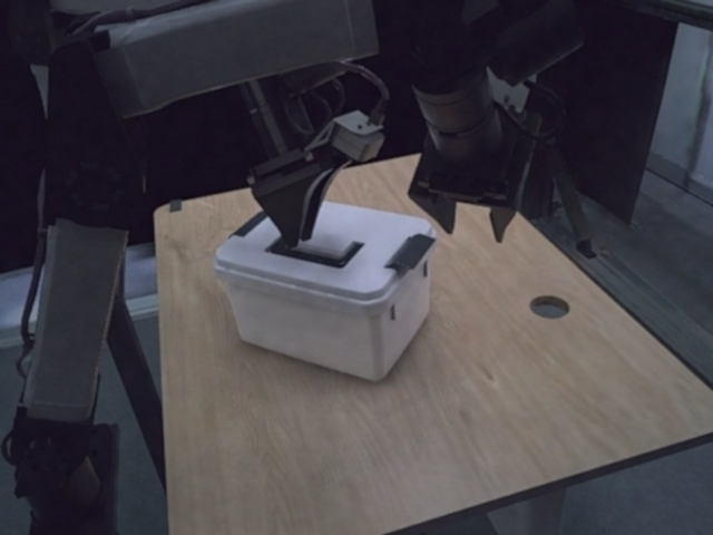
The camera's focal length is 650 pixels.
- depth from camera for the spot at (301, 59)
Measure in cm. Answer in a sentence.
- The depth of the spot at (301, 59) is 44.3 cm.
- Tell me if the spot at (597, 198) is farther away than the white box lid at pixel (351, 241). Return a boolean.
- True
- Tell me the distance from the viewpoint to the spot at (273, 387). Measure in cm. Answer in a sentence.
- The distance between the lens and the spot at (273, 387) is 79.3 cm.
- i need the depth for the spot at (627, 459)
Measure in cm. Answer in a sentence.
- From the viewpoint of this photo, the spot at (627, 459) is 66.3 cm away.
- So how far away from us is the spot at (86, 70) in this picture in cm? Answer in a sentence.
- In this image, the depth of the spot at (86, 70) is roughly 39.8 cm.
- Between the spot at (38, 337) and the spot at (247, 140), which is further from where the shot was taken? Answer in a sentence.
- Measured from the camera, the farther of the spot at (247, 140) and the spot at (38, 337) is the spot at (247, 140).
